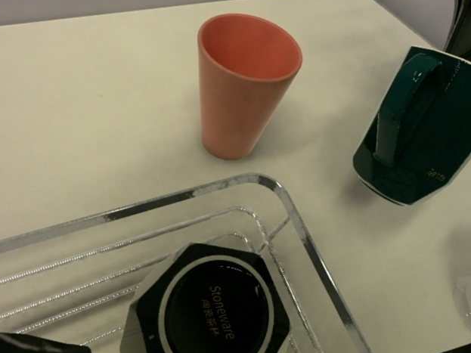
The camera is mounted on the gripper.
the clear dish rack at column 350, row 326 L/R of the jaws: Right.
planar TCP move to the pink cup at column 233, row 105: 0.024 m left / 0.072 m up.
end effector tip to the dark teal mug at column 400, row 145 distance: 0.186 m.
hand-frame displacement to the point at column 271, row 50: 0.008 m right / 0.127 m up / 0.229 m forward.
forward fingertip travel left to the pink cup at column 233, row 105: 0.185 m.
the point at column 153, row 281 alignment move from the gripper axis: 0.045 m left / 0.012 m down.
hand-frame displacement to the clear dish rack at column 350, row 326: 0.045 m right / 0.047 m down / 0.077 m forward.
